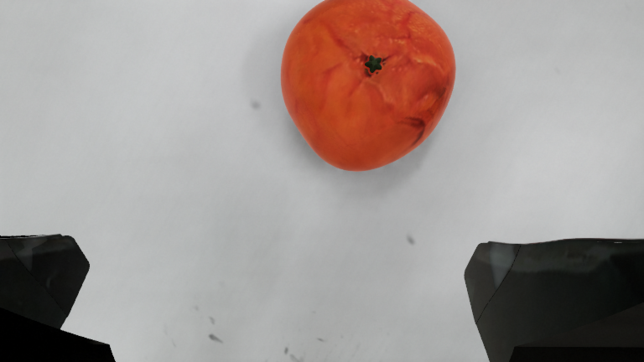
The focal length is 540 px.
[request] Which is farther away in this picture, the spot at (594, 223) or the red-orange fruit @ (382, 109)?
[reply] spot at (594, 223)
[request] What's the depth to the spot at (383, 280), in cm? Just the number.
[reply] 25.3
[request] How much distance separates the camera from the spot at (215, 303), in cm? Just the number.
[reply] 25.5
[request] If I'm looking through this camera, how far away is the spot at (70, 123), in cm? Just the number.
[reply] 25.0
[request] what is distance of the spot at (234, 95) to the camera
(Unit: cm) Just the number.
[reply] 24.8
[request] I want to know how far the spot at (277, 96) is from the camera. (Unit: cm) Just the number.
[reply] 24.8
